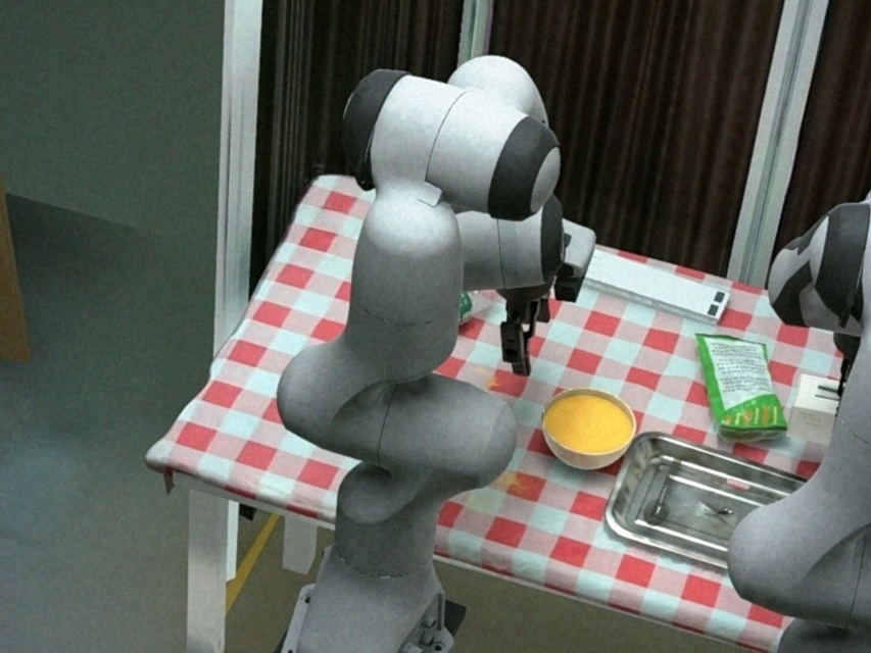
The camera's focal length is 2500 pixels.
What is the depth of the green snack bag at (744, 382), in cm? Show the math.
Physical span ~ 8.5 cm
Edges: (707, 393), (770, 375)
Apparent span = sqrt((770 - 707)**2 + (393 - 375)**2) = 66 px
Distance = focal length * physical span / apparent span = 2500 * 8.5 / 66 = 322.0 cm
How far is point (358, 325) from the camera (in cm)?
246.6
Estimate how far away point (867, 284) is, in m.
2.360
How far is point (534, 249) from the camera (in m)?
2.770
